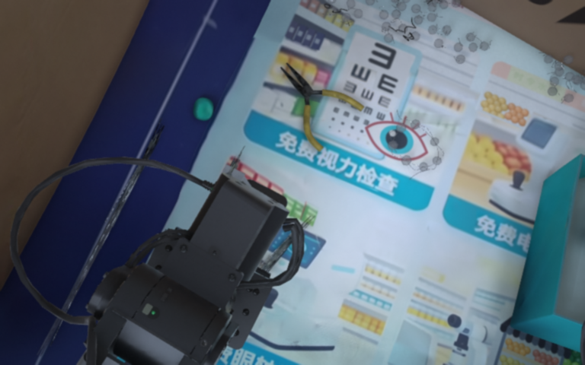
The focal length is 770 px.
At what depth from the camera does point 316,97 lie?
39.51 inches

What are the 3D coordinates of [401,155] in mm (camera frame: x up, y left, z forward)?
(35, -141, 993)

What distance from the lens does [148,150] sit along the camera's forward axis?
95.7 centimetres

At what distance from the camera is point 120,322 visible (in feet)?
1.497

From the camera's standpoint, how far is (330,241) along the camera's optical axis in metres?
0.950

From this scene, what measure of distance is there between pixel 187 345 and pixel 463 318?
558 millimetres

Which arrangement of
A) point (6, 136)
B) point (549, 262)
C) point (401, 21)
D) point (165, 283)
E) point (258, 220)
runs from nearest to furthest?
1. point (165, 283)
2. point (258, 220)
3. point (6, 136)
4. point (549, 262)
5. point (401, 21)

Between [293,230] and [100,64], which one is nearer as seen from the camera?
[293,230]

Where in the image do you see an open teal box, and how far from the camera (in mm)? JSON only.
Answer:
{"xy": [553, 217], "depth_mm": 920}

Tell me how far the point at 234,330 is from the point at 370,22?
0.644 m

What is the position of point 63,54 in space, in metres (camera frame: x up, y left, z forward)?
(0.129, 0.231, 0.778)

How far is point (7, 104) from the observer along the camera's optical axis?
69.3cm

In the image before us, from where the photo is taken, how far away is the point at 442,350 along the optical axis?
0.927 meters

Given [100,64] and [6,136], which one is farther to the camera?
[100,64]

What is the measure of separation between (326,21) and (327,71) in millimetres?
73

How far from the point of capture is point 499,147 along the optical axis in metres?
1.011

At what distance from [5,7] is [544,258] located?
0.641m

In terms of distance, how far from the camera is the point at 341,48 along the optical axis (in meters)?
1.028
